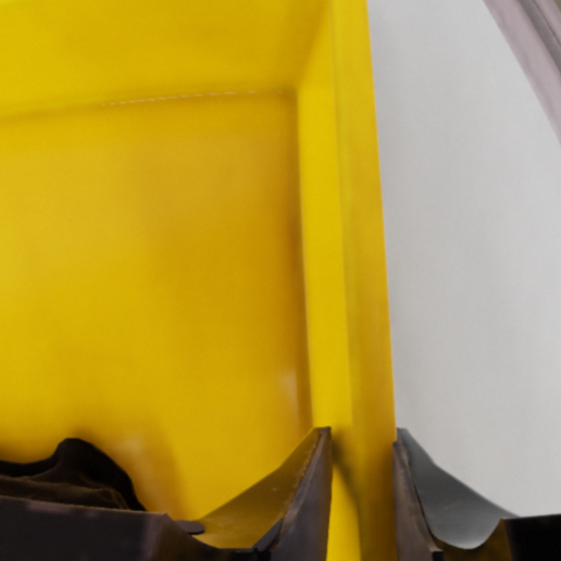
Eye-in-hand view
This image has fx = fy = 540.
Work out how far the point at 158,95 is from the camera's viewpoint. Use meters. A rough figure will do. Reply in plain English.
About 0.20 metres from the camera.
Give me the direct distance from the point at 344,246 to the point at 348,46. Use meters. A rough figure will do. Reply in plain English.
approx 0.05 metres
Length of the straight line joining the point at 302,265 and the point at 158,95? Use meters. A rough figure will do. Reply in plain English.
0.09 metres
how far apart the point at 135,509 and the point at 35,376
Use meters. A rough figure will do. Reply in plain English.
I'd say 0.06 metres.
